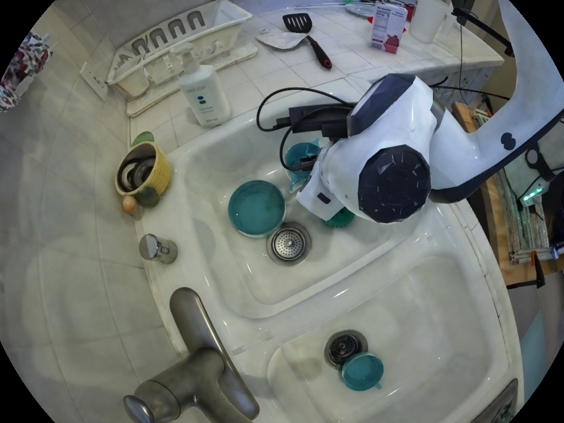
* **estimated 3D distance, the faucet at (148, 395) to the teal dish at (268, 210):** 489 mm
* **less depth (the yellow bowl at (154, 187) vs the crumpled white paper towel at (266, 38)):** The yellow bowl
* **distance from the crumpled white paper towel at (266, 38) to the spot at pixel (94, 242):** 713 mm
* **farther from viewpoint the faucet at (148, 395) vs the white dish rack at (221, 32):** The white dish rack
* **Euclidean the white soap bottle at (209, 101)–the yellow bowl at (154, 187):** 194 mm
